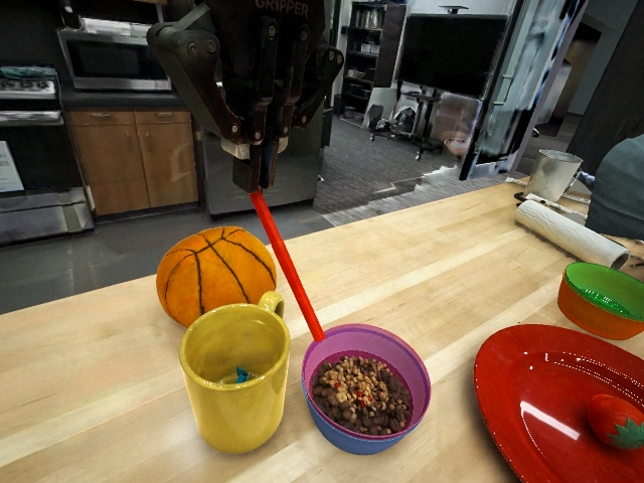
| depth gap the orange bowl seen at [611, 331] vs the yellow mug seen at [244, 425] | 18 centimetres |
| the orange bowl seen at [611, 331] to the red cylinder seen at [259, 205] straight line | 50 centimetres |
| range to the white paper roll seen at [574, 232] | 63 centimetres |
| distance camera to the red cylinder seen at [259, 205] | 25 centimetres |
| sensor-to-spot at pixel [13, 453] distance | 28 centimetres |
